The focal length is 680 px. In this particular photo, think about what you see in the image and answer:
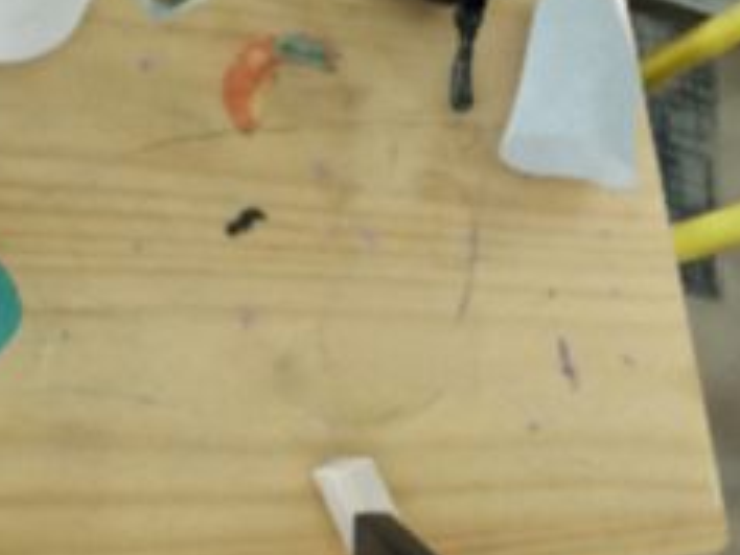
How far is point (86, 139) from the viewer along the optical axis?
269 mm

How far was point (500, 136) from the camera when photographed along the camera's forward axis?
0.403 meters

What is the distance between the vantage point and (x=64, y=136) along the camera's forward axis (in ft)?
0.866

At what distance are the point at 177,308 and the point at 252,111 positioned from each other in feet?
0.335

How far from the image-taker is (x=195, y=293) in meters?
0.281

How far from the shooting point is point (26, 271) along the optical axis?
0.240m

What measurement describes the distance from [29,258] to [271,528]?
0.147m

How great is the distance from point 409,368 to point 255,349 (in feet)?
0.251

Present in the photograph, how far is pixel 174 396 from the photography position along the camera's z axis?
264 mm

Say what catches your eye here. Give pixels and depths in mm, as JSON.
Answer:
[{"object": "grey sheet", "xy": [587, 120], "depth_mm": 398}]

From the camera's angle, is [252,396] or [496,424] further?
[496,424]

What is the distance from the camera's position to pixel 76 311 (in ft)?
0.815

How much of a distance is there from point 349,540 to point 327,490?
2.2cm

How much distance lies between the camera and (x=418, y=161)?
14.50 inches

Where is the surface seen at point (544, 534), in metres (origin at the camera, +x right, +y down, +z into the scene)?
(0.073, 0.121, 0.353)

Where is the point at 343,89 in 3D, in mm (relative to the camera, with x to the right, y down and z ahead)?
(-18, -89, 354)
